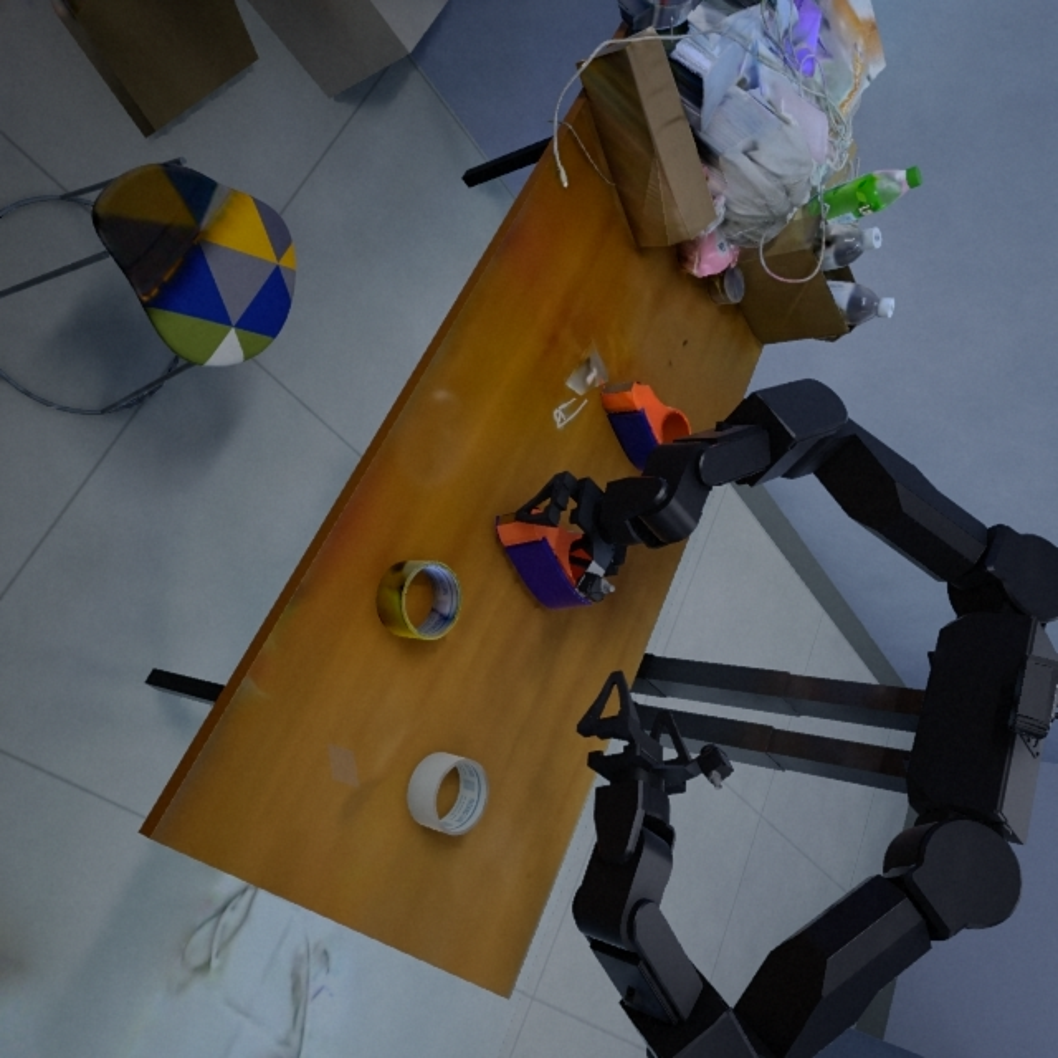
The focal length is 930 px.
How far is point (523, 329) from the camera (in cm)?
118.9
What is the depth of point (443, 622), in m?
1.050
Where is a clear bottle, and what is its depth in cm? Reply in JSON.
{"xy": [838, 255], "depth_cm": 141.1}
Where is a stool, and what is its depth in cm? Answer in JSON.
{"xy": [204, 252], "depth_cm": 122.2}
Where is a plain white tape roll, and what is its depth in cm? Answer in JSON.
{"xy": [467, 767], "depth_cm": 109.2}
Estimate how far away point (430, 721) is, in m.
1.079
